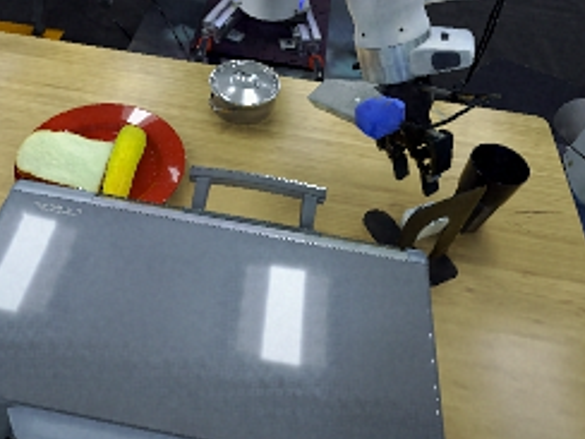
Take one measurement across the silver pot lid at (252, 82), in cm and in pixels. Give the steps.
True span ≈ 12.3 cm
Opposite edges: (208, 82), (279, 82)
Apparent span = 279 - 208 = 71 px
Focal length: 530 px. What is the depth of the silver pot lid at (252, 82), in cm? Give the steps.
Depth = focal length × true span / apparent span = 530 × 12.3 / 71 = 91.8 cm
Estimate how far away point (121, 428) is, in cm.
36.6
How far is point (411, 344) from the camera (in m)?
0.413
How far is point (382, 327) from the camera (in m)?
0.421
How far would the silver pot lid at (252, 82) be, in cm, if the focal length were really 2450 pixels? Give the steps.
Depth = focal length × true span / apparent span = 2450 × 12.3 / 71 = 424.4 cm
